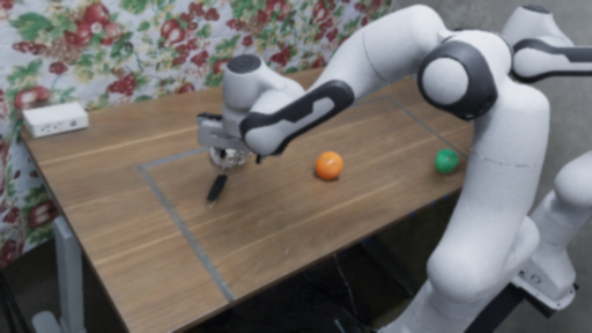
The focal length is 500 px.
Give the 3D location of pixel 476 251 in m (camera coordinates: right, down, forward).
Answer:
(0.285, 0.134, 0.787)

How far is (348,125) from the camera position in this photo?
172.2 centimetres

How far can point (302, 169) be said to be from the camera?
4.854 feet

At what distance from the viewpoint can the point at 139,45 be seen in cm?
139.0

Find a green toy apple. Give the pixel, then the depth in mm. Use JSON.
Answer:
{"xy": [445, 163], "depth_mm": 1601}

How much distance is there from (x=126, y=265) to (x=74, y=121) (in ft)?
1.559

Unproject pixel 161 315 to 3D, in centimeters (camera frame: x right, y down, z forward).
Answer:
(-27.4, 30.2, 101.5)

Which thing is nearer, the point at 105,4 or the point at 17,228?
the point at 105,4

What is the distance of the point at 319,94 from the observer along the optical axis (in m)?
0.865

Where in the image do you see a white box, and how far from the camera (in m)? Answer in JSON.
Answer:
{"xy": [46, 127], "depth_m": 1.294}

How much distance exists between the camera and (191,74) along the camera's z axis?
1591 mm

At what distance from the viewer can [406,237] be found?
235.9 centimetres

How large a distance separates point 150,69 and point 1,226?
623mm

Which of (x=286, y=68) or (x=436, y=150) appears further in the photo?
(x=286, y=68)

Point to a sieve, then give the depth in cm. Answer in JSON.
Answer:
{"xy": [220, 184], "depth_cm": 131.0}

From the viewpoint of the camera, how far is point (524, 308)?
6.474ft

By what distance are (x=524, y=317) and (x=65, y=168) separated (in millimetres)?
1759

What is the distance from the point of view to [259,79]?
0.991 metres

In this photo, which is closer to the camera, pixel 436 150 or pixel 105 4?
pixel 105 4

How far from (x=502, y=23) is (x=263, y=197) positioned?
109.9 centimetres
